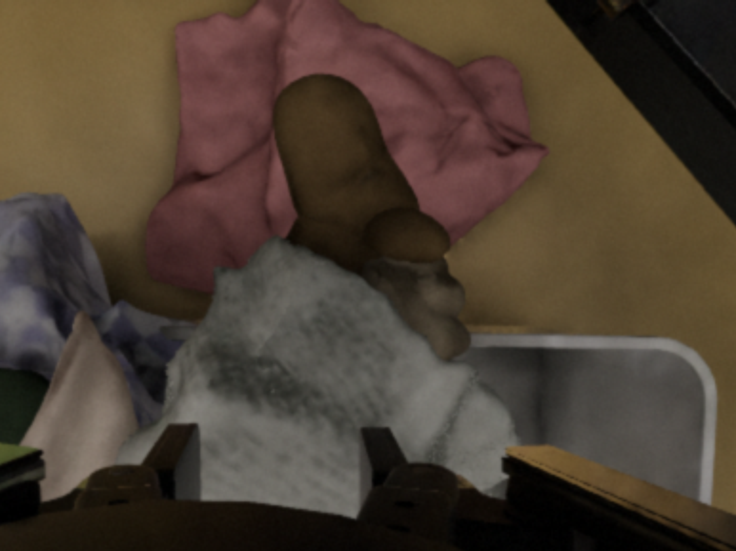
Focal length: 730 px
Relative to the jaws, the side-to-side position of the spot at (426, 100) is 7 cm right.
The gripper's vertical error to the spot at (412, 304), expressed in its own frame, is 3 cm up.
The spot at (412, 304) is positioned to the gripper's right.
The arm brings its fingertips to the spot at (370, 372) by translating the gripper 3 cm right, 1 cm up and 5 cm forward.
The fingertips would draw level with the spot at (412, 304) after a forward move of 6 cm.
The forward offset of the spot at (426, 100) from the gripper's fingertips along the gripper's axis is 20 cm.
